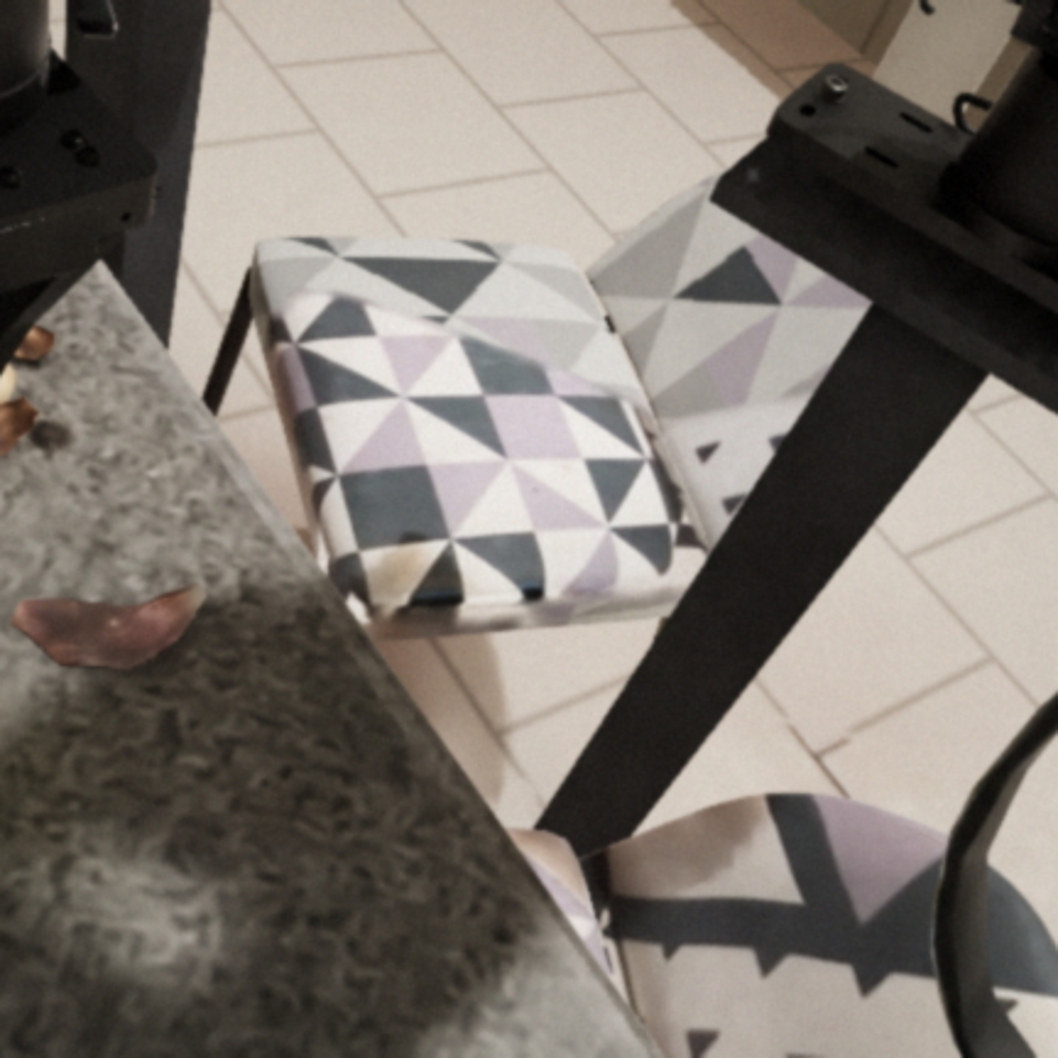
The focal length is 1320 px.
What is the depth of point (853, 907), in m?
0.601
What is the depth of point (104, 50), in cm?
73.6
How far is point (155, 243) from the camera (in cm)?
84.9
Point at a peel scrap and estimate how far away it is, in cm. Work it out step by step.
Location: (126, 650)
Edges: (29, 638), (190, 624)
Size in the image = √((190 − 29)² + (638 − 624)²) = 162 px
Physical size ≈ 4.1 cm
Depth = focal length × physical size ÷ size in the image = 1320 × 4.1 ÷ 162 = 33.4 cm
